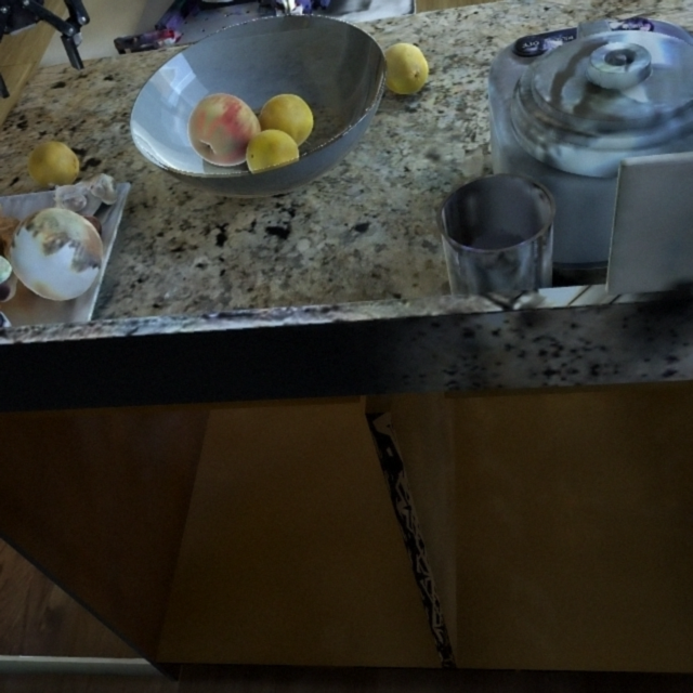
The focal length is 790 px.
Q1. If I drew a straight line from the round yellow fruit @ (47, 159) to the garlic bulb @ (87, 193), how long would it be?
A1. 99 mm

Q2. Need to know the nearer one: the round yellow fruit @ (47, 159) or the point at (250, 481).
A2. The round yellow fruit @ (47, 159)

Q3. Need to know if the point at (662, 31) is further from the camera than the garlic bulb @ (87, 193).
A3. No

